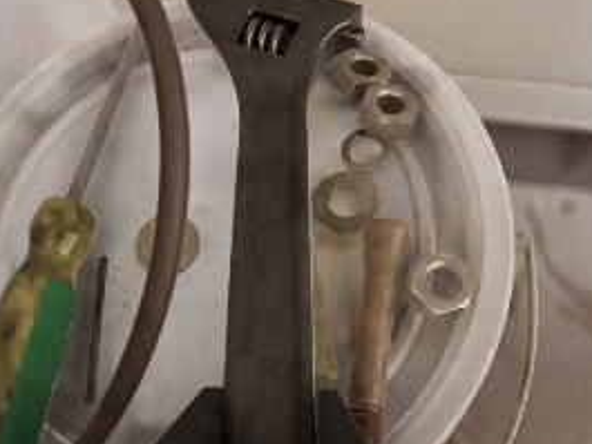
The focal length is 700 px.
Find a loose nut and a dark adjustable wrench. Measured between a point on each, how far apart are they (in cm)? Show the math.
Loose nut: at (427, 262), depth ≈ 18.0 cm
Dark adjustable wrench: at (282, 52), depth ≈ 17.6 cm
Difference across the image ≈ 6.6 cm
Depth difference = 18.0 - 17.6 = 0.4 cm
Distance = sqrt(difference across the image^2 + depth difference^2) = sqrt(6.6^2 + 0.4^2) = 6.6 cm
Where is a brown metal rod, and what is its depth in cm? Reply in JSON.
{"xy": [383, 233], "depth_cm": 18.0}
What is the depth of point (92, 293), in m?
0.194
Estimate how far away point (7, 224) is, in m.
0.206
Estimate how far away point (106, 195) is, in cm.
20.6
